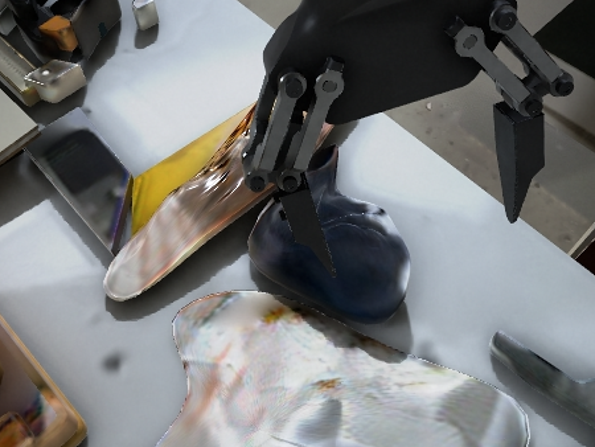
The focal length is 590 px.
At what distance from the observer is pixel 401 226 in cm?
36.3

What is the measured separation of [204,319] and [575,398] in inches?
7.76

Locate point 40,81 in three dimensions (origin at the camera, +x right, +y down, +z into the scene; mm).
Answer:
(-173, -95, 393)

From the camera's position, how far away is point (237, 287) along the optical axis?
0.340 meters

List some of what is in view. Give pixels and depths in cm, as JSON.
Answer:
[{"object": "small grey block", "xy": [143, 3], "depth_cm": 43.3}]

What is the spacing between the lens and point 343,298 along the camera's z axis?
31.8 centimetres

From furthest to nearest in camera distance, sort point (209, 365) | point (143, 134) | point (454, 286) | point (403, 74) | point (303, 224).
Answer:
point (143, 134)
point (454, 286)
point (209, 365)
point (303, 224)
point (403, 74)

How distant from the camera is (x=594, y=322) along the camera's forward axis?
13.10 inches

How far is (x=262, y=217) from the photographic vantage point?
0.352m

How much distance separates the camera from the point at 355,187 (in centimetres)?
37.7

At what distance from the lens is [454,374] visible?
1.030 feet

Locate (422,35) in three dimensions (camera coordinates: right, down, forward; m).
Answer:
(0.045, -0.068, 0.212)

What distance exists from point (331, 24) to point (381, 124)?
20.6cm

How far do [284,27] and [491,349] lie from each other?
204 mm

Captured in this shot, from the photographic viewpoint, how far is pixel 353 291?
0.316 meters

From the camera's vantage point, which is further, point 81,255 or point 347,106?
point 81,255

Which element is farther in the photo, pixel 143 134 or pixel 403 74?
pixel 143 134

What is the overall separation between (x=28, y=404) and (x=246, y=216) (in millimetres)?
159
